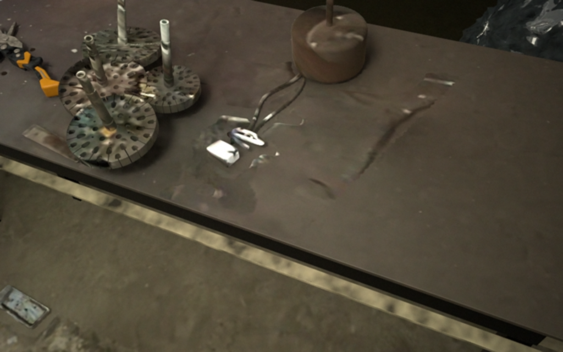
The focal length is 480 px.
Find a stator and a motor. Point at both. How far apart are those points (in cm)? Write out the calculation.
Stator: at (122, 124), depth ~ 64.7 cm
Motor: at (342, 44), depth ~ 69.3 cm
Difference in the image plane ~ 32.5 cm
Depth difference = 69.3 - 64.7 = 4.6 cm
Straight-line distance = sqrt(difference in the image plane**2 + depth difference**2) = sqrt(32.5**2 + 4.6**2) = 32.8 cm
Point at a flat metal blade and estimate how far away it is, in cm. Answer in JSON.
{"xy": [36, 131], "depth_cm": 71.0}
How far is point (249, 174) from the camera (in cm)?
64.2
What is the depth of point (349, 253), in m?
0.562
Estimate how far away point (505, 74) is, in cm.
73.6
